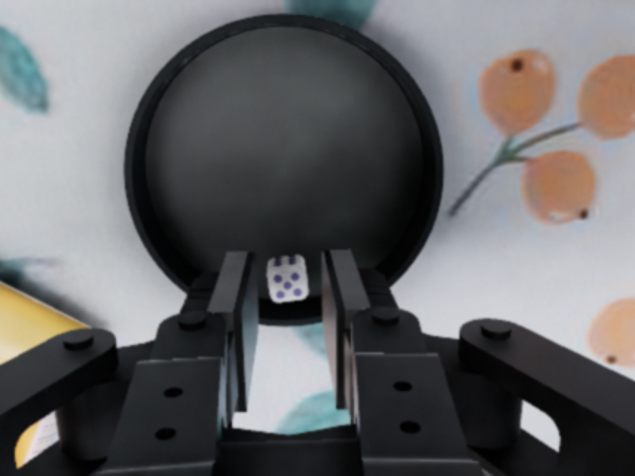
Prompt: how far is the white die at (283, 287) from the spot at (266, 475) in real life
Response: 10.4 centimeters.

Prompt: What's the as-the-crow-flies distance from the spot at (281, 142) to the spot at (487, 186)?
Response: 6.1 centimeters.

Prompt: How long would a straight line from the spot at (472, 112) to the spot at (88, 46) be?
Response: 10.6 centimeters.

